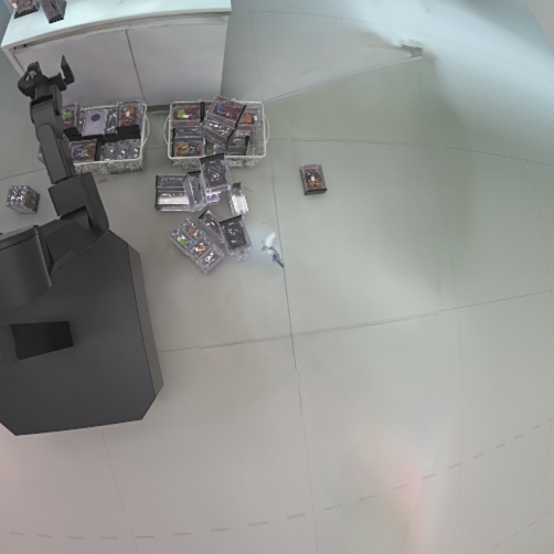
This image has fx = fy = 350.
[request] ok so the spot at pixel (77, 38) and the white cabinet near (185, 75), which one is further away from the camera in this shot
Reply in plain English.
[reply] Comparing how far the spot at pixel (77, 38) and the white cabinet near (185, 75) are from the camera, the farther is the white cabinet near (185, 75).
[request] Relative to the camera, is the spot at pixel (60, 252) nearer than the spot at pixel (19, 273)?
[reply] No.
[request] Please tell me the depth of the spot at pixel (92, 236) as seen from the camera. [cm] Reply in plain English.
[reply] The distance between the lens and the spot at pixel (92, 236) is 75.4 cm.
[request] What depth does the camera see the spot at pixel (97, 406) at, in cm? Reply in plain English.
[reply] The estimated depth of the spot at pixel (97, 406) from the camera is 94.3 cm.
